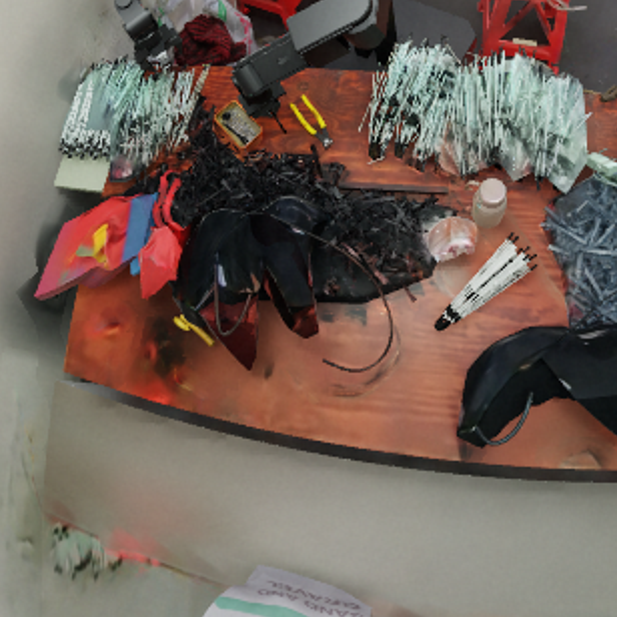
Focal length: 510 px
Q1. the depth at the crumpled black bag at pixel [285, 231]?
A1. About 1033 mm

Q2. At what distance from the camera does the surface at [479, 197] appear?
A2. About 948 mm

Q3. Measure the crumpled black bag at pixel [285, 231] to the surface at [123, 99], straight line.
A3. About 699 mm

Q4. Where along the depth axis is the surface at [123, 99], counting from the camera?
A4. About 1313 mm

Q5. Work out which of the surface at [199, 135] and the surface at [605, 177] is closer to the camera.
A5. The surface at [605, 177]

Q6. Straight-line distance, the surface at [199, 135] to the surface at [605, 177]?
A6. About 1008 mm

